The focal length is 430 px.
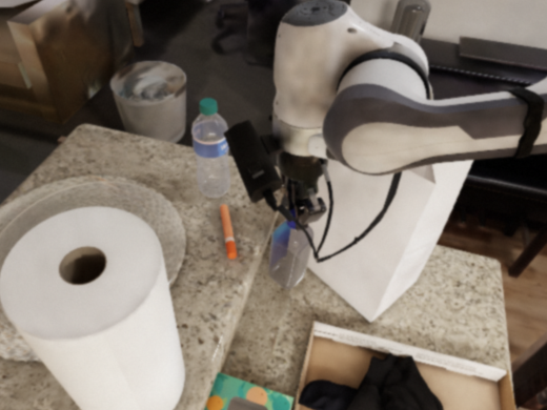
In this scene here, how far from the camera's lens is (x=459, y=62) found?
1623mm

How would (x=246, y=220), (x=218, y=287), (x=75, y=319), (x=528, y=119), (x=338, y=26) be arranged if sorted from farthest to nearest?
(x=246, y=220) → (x=218, y=287) → (x=338, y=26) → (x=528, y=119) → (x=75, y=319)

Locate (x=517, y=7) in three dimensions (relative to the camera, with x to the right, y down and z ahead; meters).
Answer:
(0.899, -0.730, 1.625)

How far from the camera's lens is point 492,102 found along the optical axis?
39.1 centimetres

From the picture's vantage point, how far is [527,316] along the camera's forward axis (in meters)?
1.831

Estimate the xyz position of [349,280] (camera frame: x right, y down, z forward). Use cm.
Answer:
(13.9, 13.8, 80.7)

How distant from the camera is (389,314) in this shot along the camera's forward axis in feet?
2.718

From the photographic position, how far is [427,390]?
2.354ft

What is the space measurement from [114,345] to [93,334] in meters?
0.030

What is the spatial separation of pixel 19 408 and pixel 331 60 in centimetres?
59.2

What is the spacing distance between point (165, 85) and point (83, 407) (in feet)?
6.793

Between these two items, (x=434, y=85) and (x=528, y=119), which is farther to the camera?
(x=434, y=85)

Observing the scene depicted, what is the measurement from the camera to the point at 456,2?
5.458 feet

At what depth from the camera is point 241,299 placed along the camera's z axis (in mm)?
706

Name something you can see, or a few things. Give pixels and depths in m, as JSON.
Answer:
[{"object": "clear water bottle", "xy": [214, 177], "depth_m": 0.796}, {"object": "white paper towel roll", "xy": [86, 340], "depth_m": 0.350}]

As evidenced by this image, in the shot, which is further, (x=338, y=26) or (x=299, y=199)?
(x=299, y=199)

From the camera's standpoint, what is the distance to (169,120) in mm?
2281

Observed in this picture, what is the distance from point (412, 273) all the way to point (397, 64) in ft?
1.652
